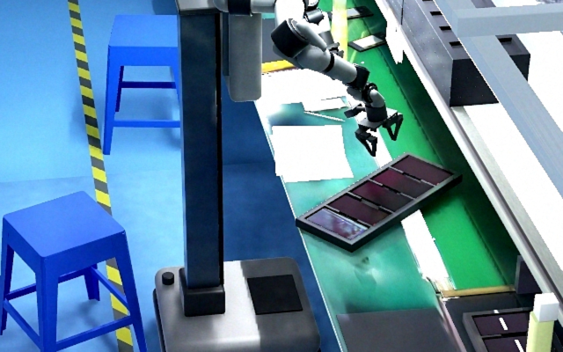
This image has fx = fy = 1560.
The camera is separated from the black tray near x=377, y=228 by 14 ft.
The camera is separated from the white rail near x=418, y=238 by 14 ft.
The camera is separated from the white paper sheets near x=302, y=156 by 15 ft.
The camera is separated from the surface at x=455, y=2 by 10 ft.
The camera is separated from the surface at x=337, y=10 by 16 ft.
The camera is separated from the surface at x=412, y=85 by 17 ft.
